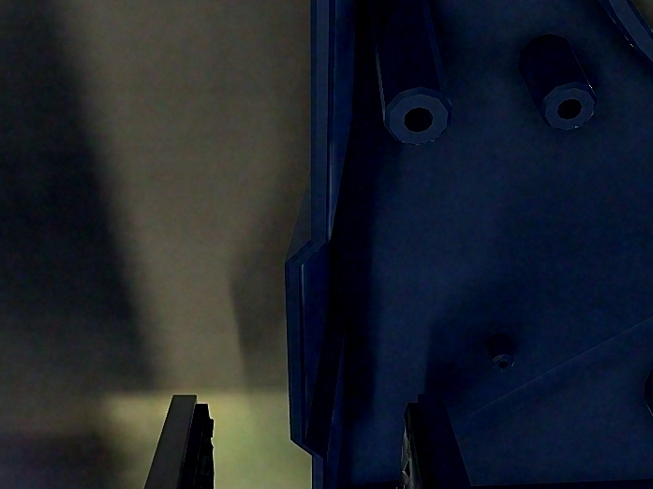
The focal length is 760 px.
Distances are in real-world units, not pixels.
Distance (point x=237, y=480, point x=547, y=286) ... 9.7 cm
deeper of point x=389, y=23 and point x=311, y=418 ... Point x=311, y=418
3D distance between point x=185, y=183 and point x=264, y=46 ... 3.0 cm
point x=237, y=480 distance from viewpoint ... 18.9 cm
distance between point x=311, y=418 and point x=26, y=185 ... 6.3 cm
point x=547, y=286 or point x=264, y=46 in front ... Point x=264, y=46
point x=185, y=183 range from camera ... 12.8 cm
